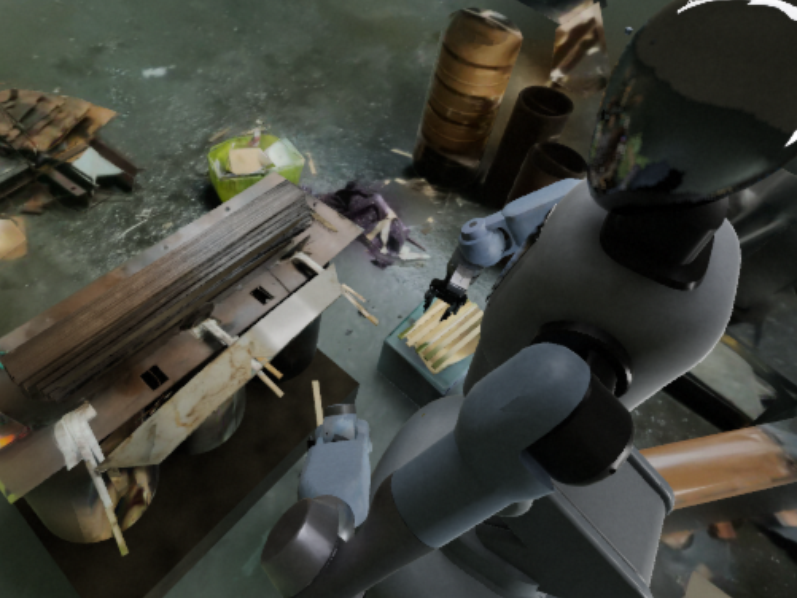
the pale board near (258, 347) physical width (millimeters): 70
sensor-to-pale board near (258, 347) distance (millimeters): 1057
